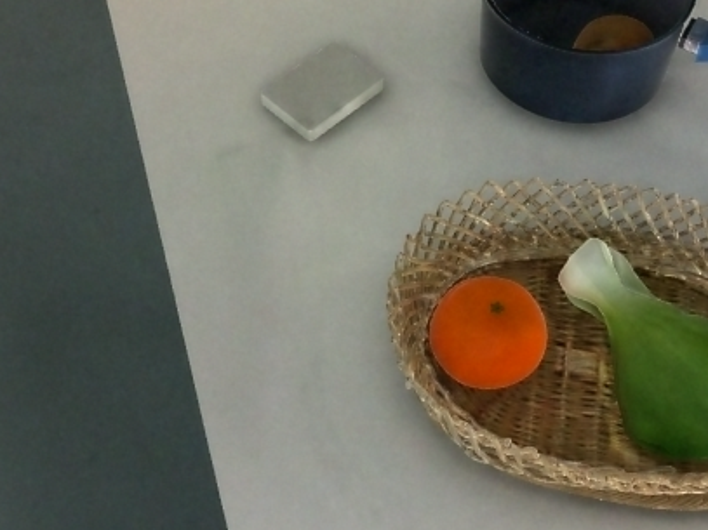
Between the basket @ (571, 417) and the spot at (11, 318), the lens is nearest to the basket @ (571, 417).
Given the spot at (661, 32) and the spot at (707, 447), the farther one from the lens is the spot at (661, 32).
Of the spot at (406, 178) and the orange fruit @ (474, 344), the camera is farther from the spot at (406, 178).
